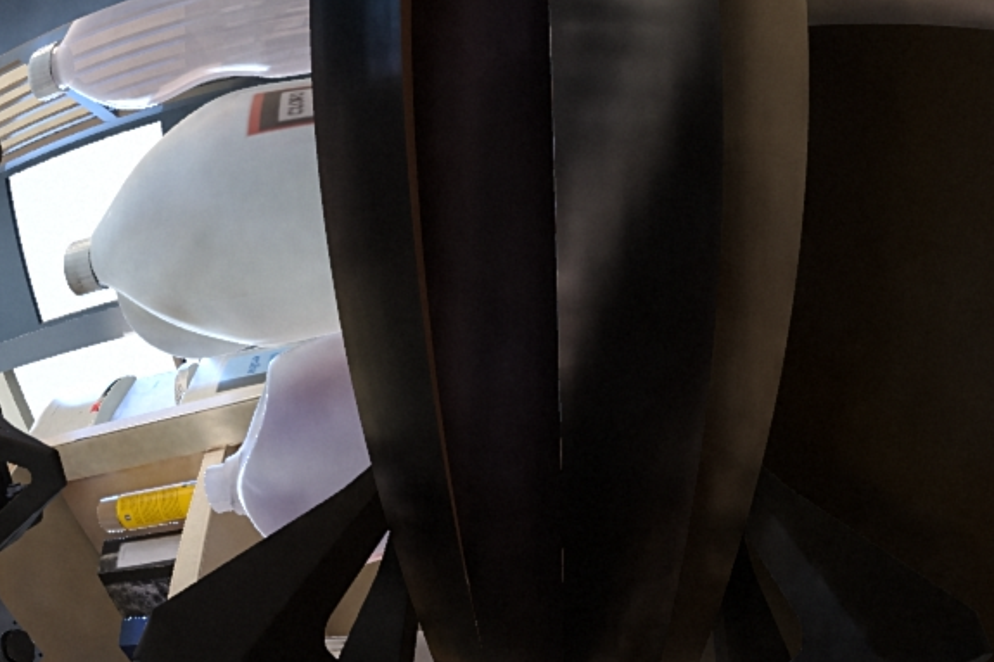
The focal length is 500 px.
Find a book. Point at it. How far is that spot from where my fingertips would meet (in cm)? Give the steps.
Where the fingertips would meet: pixel (566, 446), depth ≈ 11.6 cm
Book: pixel (609, 25), depth ≈ 4.4 cm
Ahead = object depth − fingertip depth = 4.4 − 11.6 = -7.2 cm
Right of the fingertips ≈ 0.2 cm
Down from the fingertips ≈ -5.5 cm
Distance = √(ahead² + right² + down²) = √((-7.2)² + 0.2² + (-5.5)²) = 9.1 cm
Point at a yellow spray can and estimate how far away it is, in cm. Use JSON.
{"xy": [172, 509], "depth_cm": 56.5}
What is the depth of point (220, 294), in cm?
20.4
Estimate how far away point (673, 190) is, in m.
0.051
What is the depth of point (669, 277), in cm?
5.5
